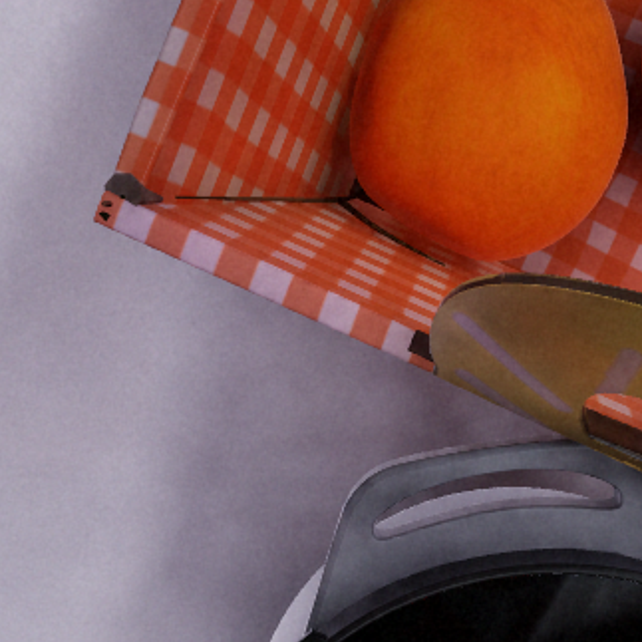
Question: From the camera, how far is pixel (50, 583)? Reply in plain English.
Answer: Approximately 0.282 m.

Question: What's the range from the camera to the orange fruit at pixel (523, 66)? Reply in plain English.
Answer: The orange fruit at pixel (523, 66) sits about 0.223 m away.

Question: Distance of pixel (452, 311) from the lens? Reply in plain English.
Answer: Roughly 0.166 m from the viewpoint.

